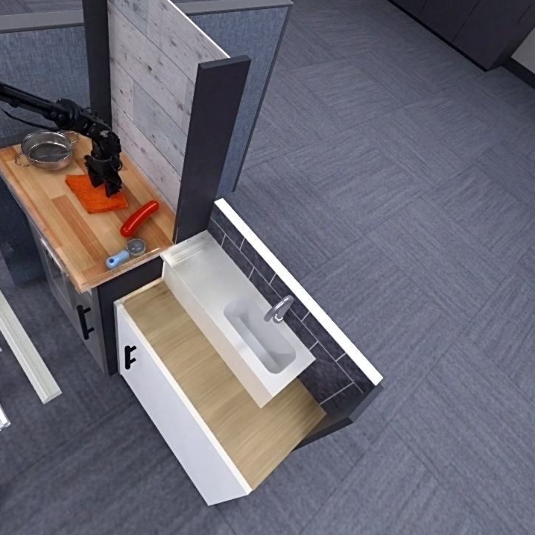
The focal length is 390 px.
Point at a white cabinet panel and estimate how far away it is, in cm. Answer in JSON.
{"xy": [222, 485], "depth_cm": 82.7}
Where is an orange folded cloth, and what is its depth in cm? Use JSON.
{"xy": [80, 186], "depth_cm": 83.4}
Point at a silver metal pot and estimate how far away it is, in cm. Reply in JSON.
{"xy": [46, 147], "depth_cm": 87.8}
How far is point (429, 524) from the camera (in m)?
1.225
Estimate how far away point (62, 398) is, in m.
1.130
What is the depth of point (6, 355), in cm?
115.2
